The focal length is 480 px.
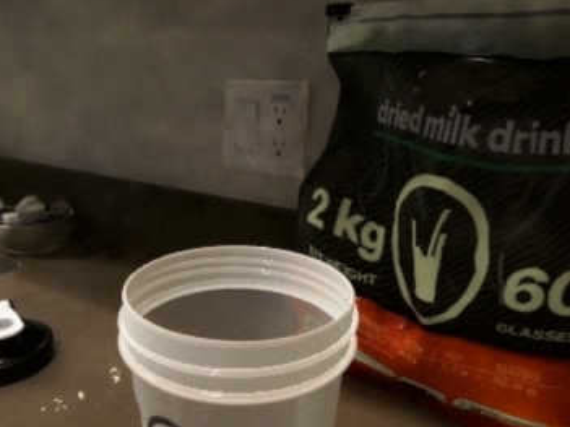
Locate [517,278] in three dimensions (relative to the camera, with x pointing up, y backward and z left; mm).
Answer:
(-45, -333, -155)

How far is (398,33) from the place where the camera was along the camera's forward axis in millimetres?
408

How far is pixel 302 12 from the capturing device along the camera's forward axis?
1.852ft

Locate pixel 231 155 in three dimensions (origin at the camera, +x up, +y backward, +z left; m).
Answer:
(0.076, -0.643, 0.072)

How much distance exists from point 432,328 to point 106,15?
2.015 ft

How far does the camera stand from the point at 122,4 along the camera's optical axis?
0.68 meters

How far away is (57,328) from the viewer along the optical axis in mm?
498

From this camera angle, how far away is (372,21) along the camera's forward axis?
1.388 feet

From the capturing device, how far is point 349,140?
0.44 m

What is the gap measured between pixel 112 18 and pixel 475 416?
2.178 feet

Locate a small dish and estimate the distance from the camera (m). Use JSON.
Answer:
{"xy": [54, 231], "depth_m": 0.692}

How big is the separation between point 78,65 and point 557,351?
0.72 meters

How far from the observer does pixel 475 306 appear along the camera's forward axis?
0.34 metres

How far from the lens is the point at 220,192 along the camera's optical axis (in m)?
0.67

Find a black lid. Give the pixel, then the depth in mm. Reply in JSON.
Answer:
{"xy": [0, 338], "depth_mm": 392}
